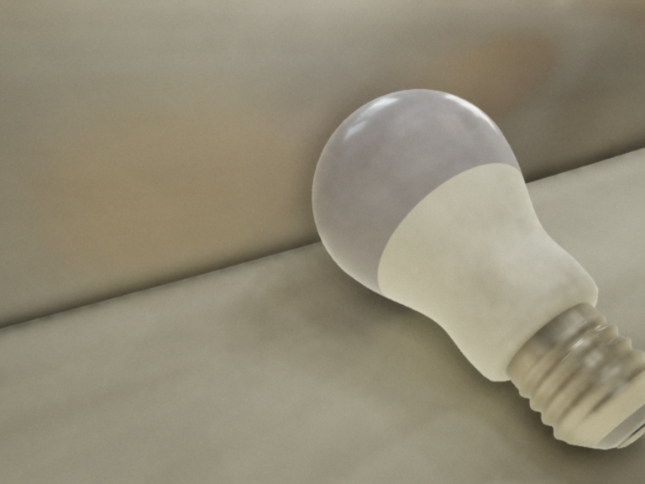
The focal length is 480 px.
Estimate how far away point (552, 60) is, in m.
0.210
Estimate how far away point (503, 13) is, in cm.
17.8
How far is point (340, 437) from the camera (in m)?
0.102
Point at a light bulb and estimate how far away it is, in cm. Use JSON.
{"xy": [446, 241], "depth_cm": 10.9}
